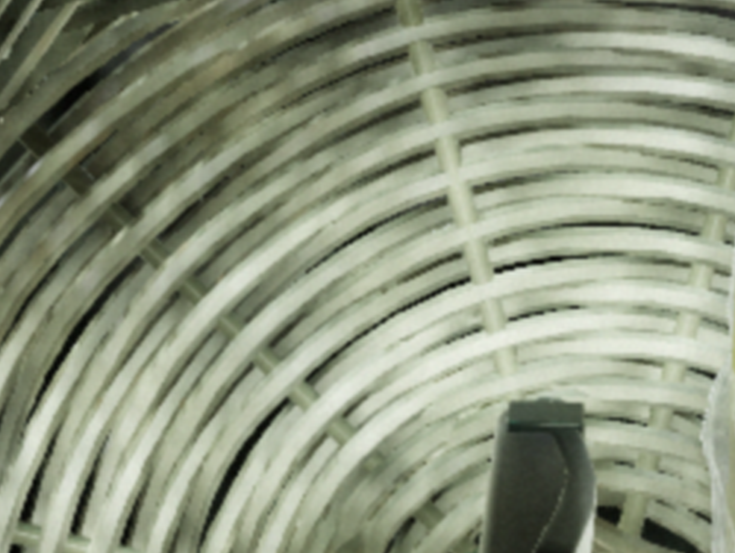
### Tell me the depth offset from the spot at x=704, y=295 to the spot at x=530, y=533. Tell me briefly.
Estimated -57 mm.

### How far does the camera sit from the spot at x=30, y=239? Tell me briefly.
Approximately 195 mm.

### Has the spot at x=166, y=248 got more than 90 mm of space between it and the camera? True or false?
True

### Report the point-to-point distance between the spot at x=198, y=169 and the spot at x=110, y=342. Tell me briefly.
My estimate is 21 mm.

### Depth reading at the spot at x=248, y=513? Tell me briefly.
Close to 195 mm.

